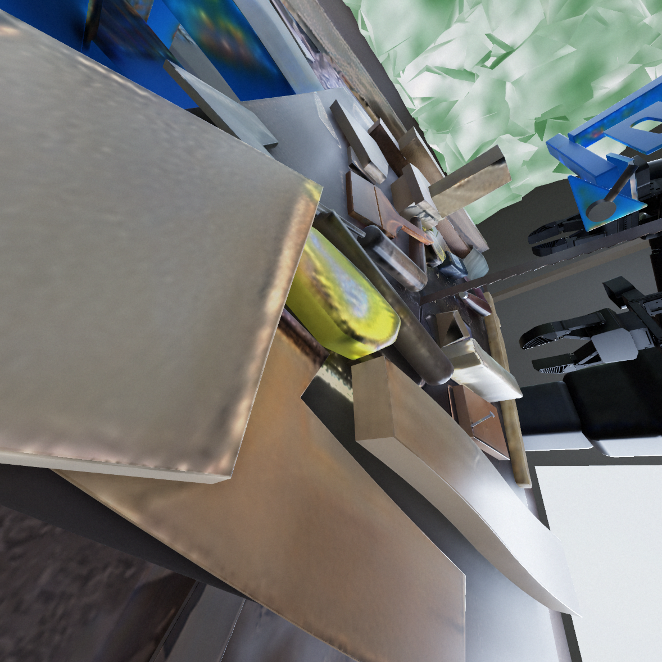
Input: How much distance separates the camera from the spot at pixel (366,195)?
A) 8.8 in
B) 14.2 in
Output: B
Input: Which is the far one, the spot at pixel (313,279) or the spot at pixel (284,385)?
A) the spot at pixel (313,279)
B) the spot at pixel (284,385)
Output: A
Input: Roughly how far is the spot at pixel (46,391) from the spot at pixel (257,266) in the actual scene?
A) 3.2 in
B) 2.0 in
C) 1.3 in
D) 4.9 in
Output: A
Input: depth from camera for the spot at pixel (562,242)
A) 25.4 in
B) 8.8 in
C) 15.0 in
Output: A
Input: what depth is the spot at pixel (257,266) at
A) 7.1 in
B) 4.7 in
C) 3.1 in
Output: B
